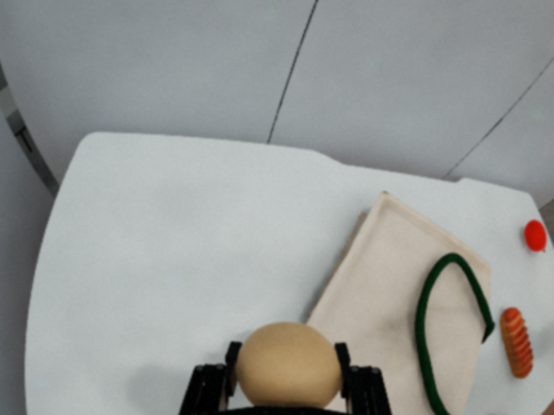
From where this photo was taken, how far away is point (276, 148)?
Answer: 16.3 in
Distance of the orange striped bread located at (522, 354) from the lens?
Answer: 10.7 in
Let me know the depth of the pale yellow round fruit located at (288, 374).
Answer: 4.2 in
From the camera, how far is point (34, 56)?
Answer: 8.5 in
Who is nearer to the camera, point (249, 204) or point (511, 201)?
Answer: point (249, 204)
